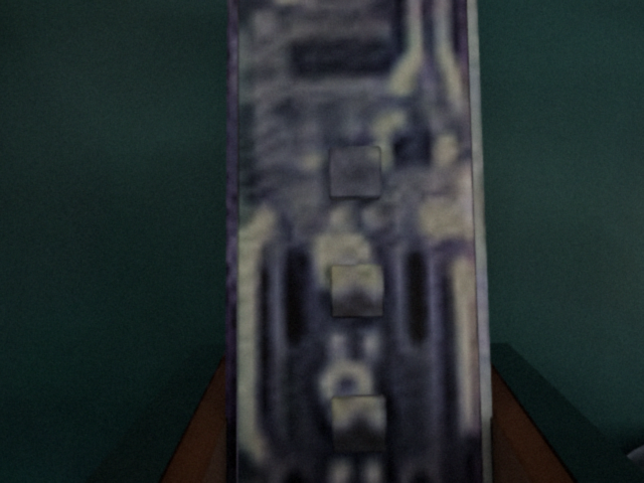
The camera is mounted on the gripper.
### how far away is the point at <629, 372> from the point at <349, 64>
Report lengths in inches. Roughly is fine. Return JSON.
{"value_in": 4}

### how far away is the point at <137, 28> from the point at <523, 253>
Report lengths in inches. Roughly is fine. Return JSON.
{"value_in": 3}

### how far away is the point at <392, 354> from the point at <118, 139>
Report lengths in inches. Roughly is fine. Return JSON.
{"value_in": 3}

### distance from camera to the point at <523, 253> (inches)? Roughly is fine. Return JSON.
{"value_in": 5}

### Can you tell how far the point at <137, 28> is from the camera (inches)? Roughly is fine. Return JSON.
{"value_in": 5}

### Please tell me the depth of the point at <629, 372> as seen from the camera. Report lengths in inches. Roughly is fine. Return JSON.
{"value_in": 5}

